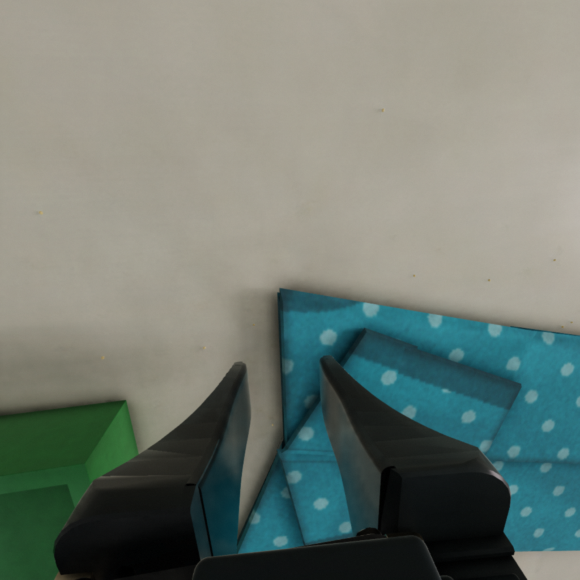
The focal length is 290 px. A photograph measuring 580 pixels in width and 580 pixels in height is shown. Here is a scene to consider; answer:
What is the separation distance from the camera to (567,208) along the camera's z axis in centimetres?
15.4

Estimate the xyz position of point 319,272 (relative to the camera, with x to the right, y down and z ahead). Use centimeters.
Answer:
(1.4, -0.8, 14.5)

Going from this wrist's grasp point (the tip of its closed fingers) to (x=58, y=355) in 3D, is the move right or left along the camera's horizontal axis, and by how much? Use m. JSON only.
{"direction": "left", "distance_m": 0.106}

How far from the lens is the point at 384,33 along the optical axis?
0.12 meters

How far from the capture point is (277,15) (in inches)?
4.56

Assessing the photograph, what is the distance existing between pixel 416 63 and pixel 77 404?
0.22m

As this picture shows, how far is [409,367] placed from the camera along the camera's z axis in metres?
0.15

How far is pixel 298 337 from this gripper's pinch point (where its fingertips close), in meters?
0.03

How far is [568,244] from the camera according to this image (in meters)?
0.16

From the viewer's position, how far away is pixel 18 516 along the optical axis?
5.93 inches

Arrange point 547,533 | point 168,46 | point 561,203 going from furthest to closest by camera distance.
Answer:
1. point 547,533
2. point 561,203
3. point 168,46

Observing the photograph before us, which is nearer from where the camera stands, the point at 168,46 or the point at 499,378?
the point at 168,46

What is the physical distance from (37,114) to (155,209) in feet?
0.17

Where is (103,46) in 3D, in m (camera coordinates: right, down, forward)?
(-0.070, -0.091, 0.111)

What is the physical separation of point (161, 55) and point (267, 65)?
4.1cm

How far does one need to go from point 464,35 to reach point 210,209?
13.3 centimetres

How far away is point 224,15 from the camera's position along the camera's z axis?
11.3 cm

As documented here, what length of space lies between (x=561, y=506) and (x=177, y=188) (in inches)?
12.13

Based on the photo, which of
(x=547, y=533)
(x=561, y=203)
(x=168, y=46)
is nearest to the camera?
(x=168, y=46)

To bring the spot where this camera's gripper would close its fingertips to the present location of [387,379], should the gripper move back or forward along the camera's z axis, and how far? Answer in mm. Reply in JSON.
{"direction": "forward", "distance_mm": 29}

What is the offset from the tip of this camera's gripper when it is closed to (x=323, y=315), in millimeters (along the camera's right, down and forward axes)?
(18, -24, 20)

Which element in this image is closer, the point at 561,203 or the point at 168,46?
the point at 168,46

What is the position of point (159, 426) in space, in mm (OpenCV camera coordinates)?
(-68, 71, 154)

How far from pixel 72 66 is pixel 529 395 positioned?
0.881ft

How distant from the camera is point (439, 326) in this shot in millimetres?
151

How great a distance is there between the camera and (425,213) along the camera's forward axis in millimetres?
144
